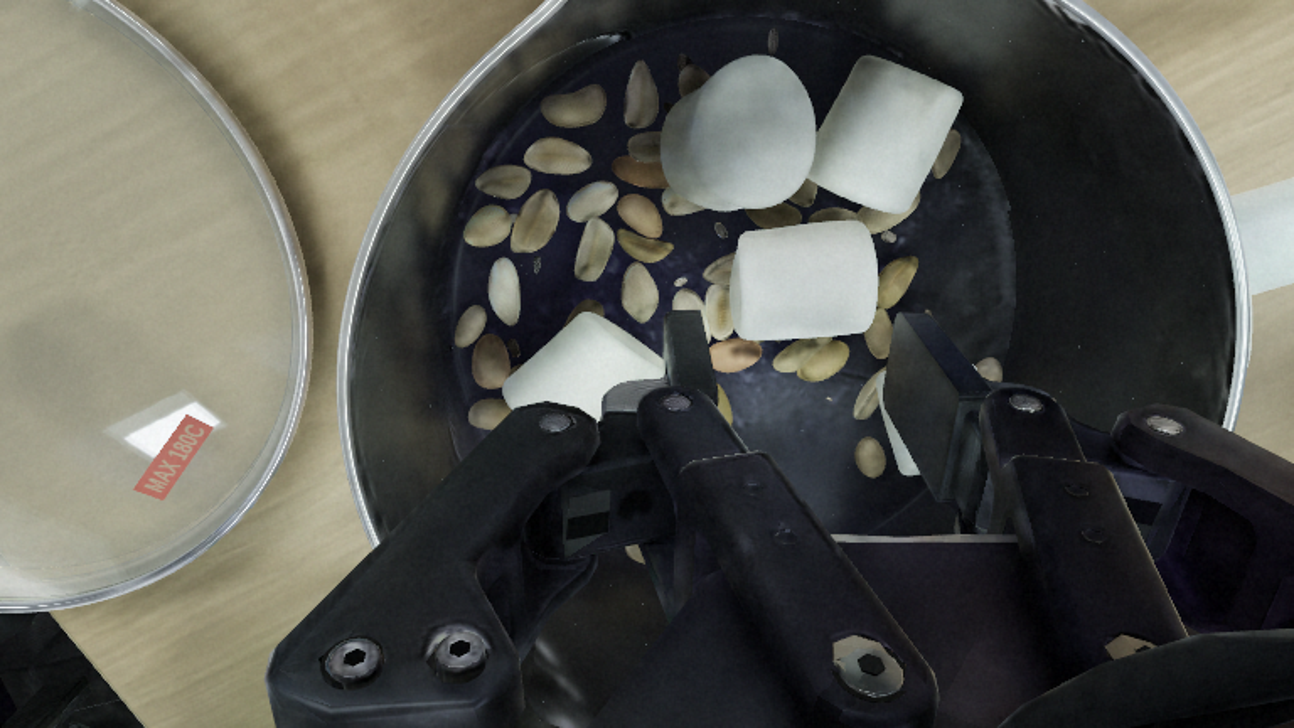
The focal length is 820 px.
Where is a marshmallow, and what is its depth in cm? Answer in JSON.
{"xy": [818, 290], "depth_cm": 18.5}
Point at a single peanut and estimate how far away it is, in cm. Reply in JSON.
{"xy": [489, 219], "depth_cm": 20.3}
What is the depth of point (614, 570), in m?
0.232
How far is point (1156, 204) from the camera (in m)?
0.156
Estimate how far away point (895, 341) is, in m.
0.167
